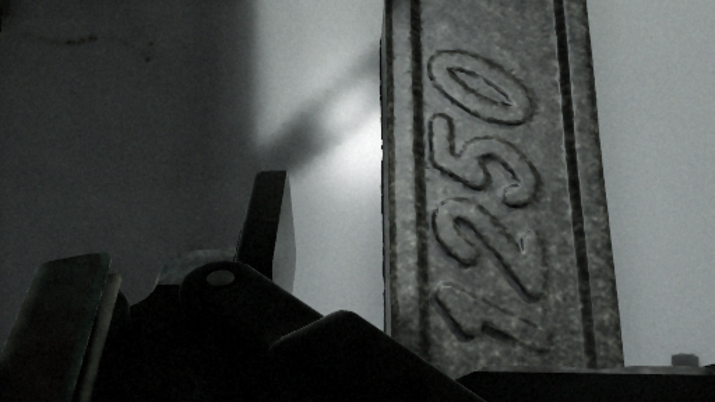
Give the sideways, vertical and forward/back distances from the fingertips to point (552, 31). Measure in metres.
0.018 m right, 0.020 m up, 0.042 m forward.
Give the straight-line distance between point (414, 207) and the tool tip. Measure in metres.
0.022 m.
does the gripper's pointing line pass within 0.02 m of point (313, 272)
(yes/no)
No.
How far forward is point (313, 272), measured from the fingertips along where the gripper points (metres)?
0.023 m.
